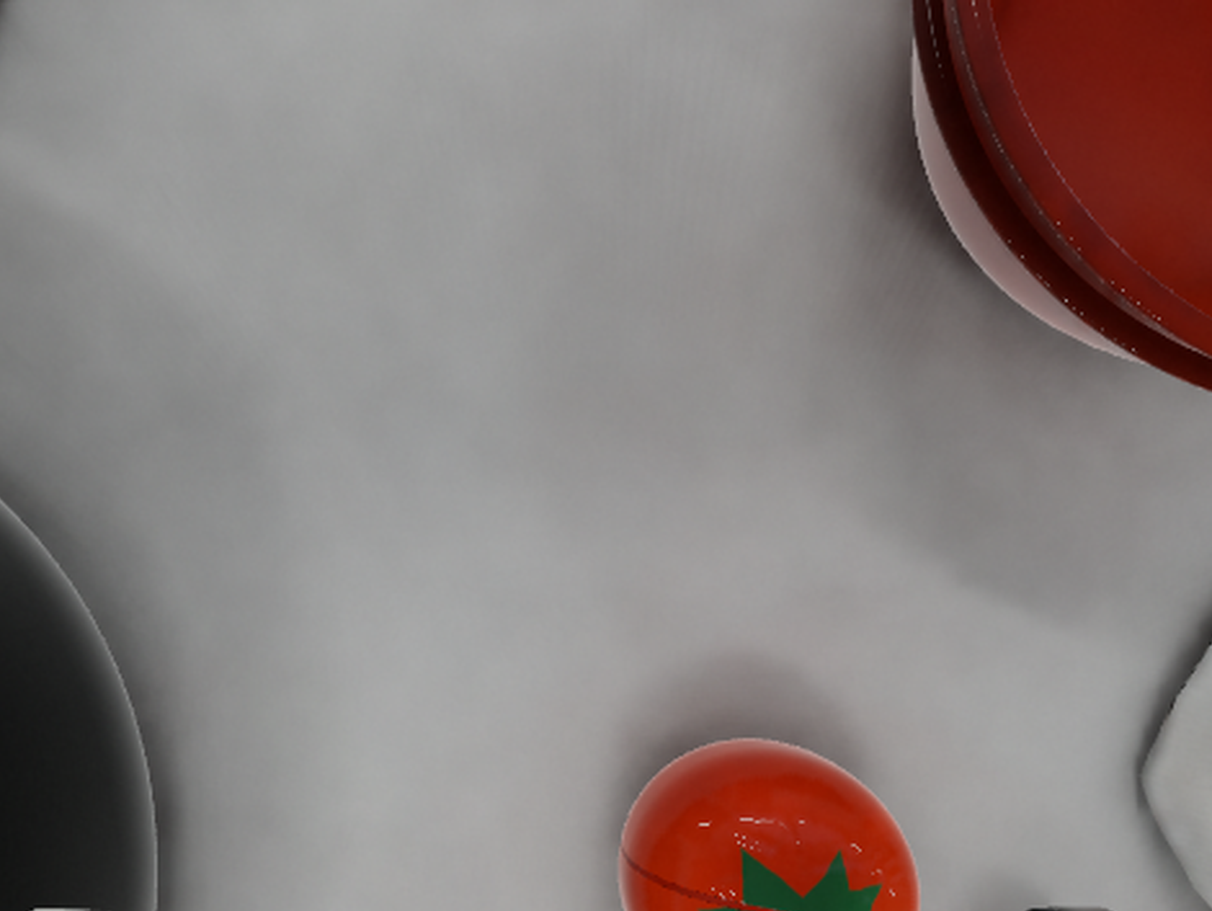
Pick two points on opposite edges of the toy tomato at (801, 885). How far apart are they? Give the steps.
True size ~ 5.9 cm
Edge pixels: (619, 885), (919, 885)
Size in pixels = 919 - 619 = 300 px
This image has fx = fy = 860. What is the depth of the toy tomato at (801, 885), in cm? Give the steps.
Depth = focal length * true size / size in pixels = 860 * 5.9 / 300 = 16.9 cm
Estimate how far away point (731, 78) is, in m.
0.22
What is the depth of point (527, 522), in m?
0.21
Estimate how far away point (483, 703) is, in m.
0.21
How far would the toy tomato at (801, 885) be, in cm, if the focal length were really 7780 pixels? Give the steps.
Depth = focal length * true size / size in pixels = 7780 * 5.9 / 300 = 153.0 cm
